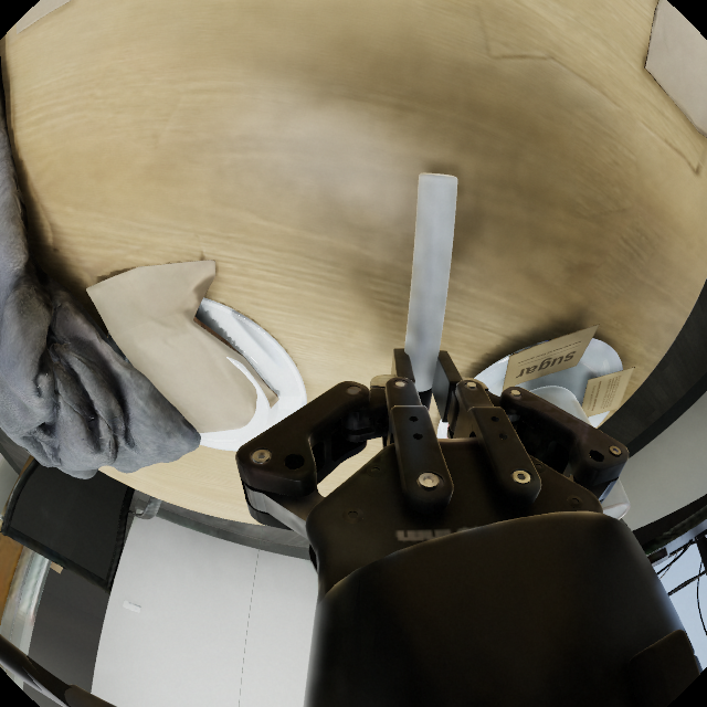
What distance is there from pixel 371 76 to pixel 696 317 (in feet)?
6.265

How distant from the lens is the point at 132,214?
0.159 metres

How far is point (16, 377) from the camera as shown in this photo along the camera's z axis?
0.124 m

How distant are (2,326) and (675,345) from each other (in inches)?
83.15

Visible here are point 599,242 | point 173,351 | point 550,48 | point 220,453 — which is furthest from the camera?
point 220,453

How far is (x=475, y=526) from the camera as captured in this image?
6.6cm

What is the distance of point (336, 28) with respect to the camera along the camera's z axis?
0.099 m

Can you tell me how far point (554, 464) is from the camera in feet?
0.349

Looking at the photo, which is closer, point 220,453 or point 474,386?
point 474,386

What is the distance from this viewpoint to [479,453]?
91 mm

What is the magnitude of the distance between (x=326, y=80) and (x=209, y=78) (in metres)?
0.061

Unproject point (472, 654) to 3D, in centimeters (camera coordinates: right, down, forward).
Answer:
(1.3, 3.4, 2.4)

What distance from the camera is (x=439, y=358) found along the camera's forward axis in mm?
156

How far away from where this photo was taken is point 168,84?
111 millimetres

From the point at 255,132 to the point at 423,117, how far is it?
85mm

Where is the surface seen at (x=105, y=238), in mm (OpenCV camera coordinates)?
(-169, -79, 167)
